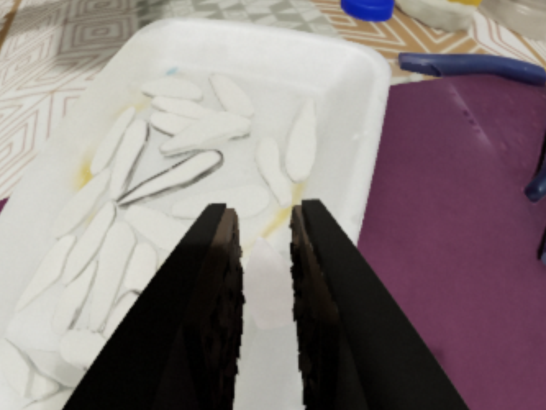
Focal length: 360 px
How far into the scene is the spot at x=223, y=251, counting from the camera? Answer: approximately 5.6 cm
does the white foam tray @ x=12, y=261 sit closer to the lens than the spot at x=281, y=107 does Answer: yes
Tell me the distance between the petal @ x=81, y=261 and the white foam tray @ x=12, y=261. Answer: approximately 3.6 cm
Does the camera see the petal @ x=81, y=261 at a greater distance than the spot at x=264, y=366? Answer: yes
Could you check if the spot at x=68, y=169 is closer to the camera than 7 cm? Answer: no
